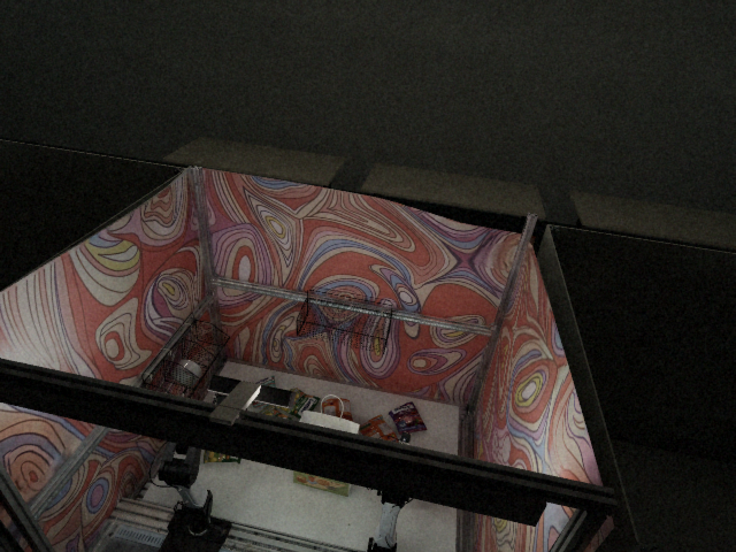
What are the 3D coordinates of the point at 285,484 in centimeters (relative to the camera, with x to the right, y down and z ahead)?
(-30.3, 76.9, 169.7)

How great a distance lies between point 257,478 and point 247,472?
4.7 cm

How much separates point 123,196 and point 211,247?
1.279ft

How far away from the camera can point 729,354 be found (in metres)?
1.679

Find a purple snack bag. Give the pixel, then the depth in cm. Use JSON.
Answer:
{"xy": [404, 418], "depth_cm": 194.7}

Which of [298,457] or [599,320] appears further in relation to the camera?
[599,320]

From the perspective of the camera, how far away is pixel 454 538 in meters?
1.582

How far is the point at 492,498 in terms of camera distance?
736mm

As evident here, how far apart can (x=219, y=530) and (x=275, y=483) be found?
0.243 meters

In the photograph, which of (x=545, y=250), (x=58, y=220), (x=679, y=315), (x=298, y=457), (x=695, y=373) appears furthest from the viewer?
(x=58, y=220)

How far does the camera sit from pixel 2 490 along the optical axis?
1.070 metres

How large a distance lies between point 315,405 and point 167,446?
30.20 inches

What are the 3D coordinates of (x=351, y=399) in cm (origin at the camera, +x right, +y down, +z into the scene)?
(-7.4, 55.1, 205.3)

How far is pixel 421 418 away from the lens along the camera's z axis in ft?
6.556

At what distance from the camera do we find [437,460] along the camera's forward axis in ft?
2.443

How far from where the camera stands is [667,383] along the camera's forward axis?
1.800m

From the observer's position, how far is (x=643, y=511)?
172.0 centimetres

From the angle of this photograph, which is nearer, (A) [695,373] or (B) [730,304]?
(B) [730,304]
